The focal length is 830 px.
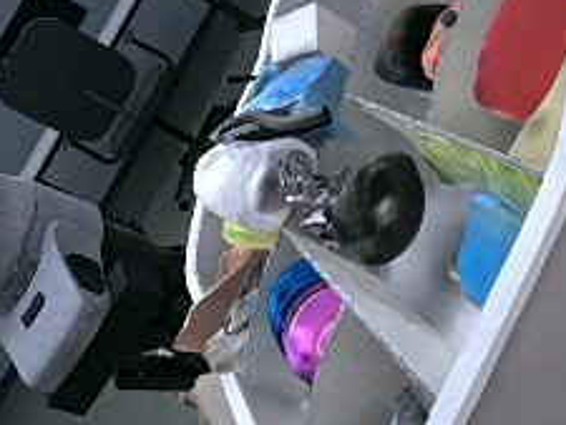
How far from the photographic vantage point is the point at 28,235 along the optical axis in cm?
48.6

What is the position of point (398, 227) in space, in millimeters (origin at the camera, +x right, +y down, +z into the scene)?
(28, 3, 205)

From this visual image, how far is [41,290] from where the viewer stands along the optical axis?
0.479 metres

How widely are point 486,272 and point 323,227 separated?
63 millimetres

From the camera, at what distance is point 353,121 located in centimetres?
24.6

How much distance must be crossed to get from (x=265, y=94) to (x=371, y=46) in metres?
0.037

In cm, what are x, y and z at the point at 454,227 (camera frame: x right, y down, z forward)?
(4.8, 0.4, 23.6)

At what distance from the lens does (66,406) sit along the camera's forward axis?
19.62 inches

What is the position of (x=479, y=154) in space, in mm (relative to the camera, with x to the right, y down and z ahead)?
(40, -12, 168)

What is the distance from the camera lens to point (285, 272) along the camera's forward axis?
0.809ft

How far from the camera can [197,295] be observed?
325 mm

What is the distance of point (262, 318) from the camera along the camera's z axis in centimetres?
25.5

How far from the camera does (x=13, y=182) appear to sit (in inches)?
19.71

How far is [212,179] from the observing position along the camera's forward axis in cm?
25.5
